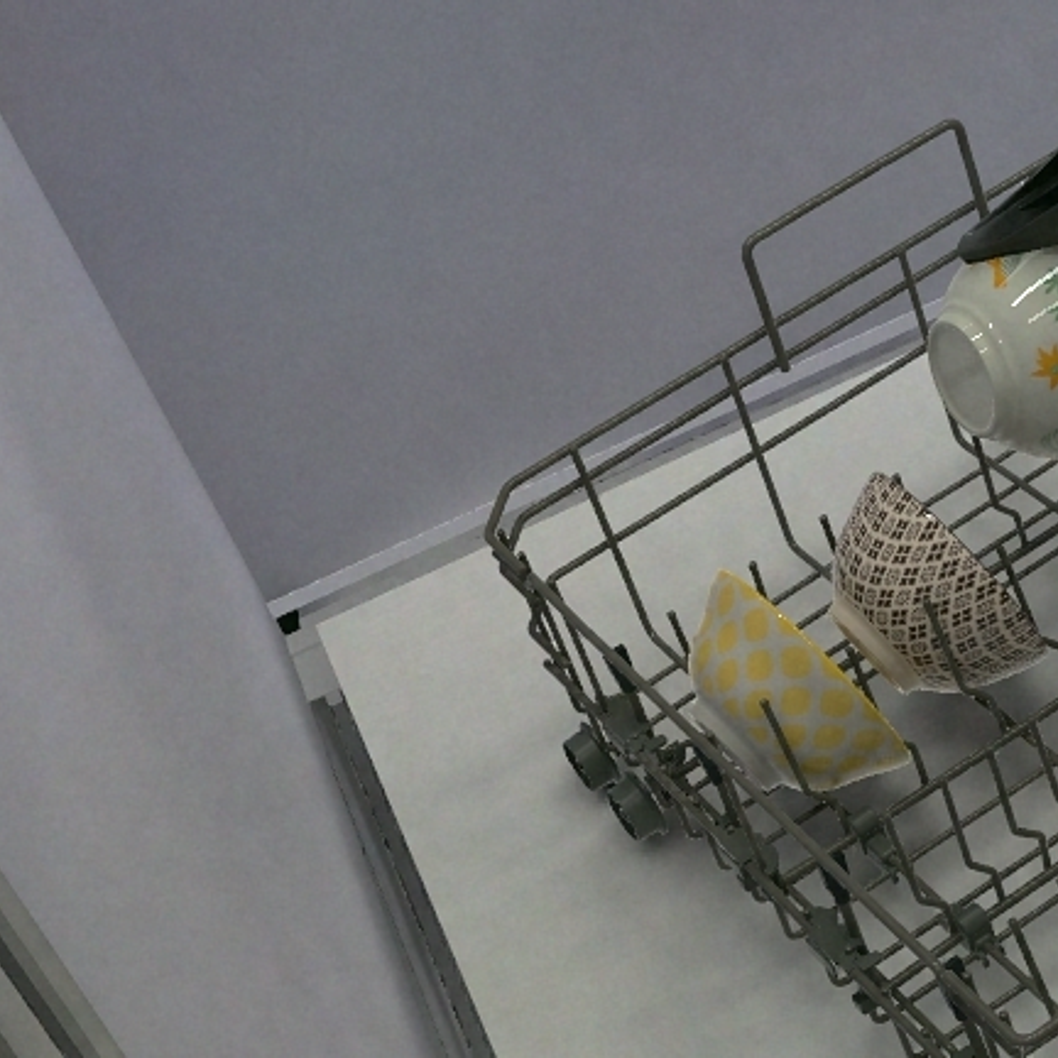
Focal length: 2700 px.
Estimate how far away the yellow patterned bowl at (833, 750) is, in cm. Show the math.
True size ~ 9.8 cm
Edges: (698, 627), (851, 780)
Size in pixels = sqrt((851 - 698)**2 + (780 - 627)**2) = 216 px
Depth = focal length * true size / size in pixels = 2700 * 9.8 / 216 = 122.5 cm
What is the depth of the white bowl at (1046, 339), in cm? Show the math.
True size ~ 9.6 cm
Edges: (1010, 255), (1051, 459)
Size in pixels = sqrt((1051 - 1010)**2 + (459 - 255)**2) = 208 px
Depth = focal length * true size / size in pixels = 2700 * 9.6 / 208 = 124.6 cm
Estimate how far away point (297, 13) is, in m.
1.36
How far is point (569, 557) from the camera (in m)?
1.50
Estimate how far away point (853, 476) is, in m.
1.49
